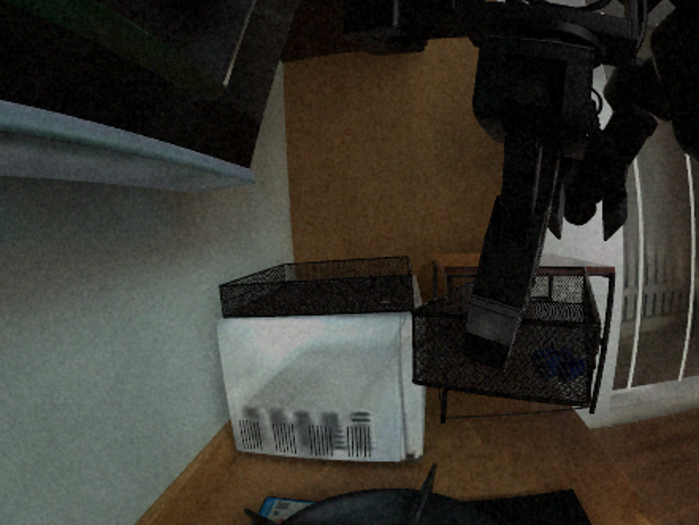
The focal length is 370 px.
Q: I want to know how far the black metal rack at x=599, y=373 is from the camera.
A: 52.7 cm
Q: Can you tell how much farther the camera is from the brown wooden board at x=462, y=267 than from the white appliance at x=359, y=390?
A: 8.3 cm
Q: Quick check: how far is the black metal rack at x=599, y=373 from the brown wooden board at x=462, y=267?
A: 32.2 cm
Q: Find out if the black mesh tray at x=317, y=298 is farther than 26 cm from the camera
Answer yes or no.
A: Yes
Q: Say the depth of point x=541, y=73.
A: 14.2 cm
Q: Need depth of point x=495, y=3 from the camera.
A: 15.5 cm
Q: Is it the case that point x=533, y=22 is closer to the camera than point x=378, y=413? Answer yes or no.
A: Yes
Q: Need depth of point x=553, y=522 from the camera.
A: 30.4 cm
